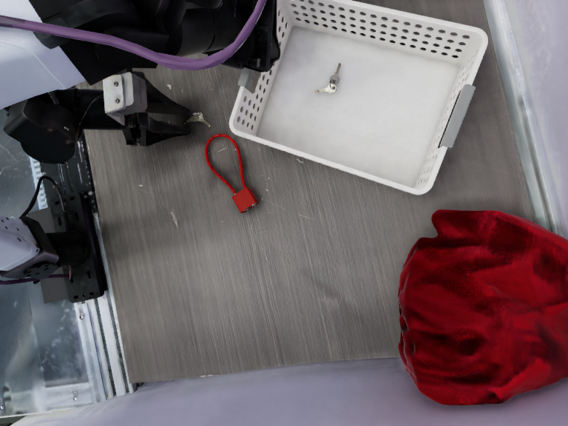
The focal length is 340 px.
So how far away from us is the red cable lock seen at (244, 198) in this picture? About 55.0 centimetres
So how far away from us is the white plastic basket seen at (379, 132) in this picture? About 51.3 centimetres
So how far away from us is the red cloth seen at (468, 279) in this picture? About 40.0 centimetres
